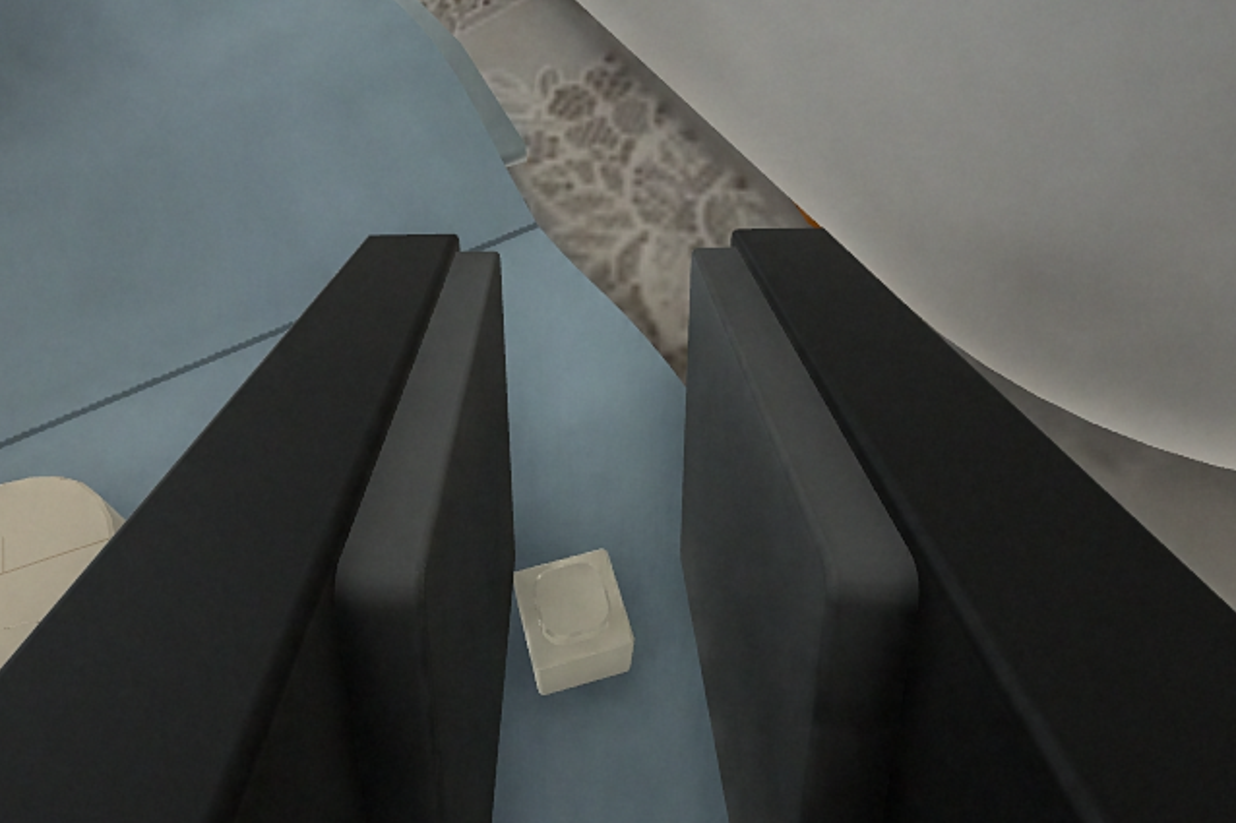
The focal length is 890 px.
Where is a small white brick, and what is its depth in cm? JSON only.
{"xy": [576, 624], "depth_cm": 6.6}
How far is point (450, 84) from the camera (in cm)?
11.7
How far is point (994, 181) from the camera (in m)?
0.072
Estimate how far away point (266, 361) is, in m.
0.043
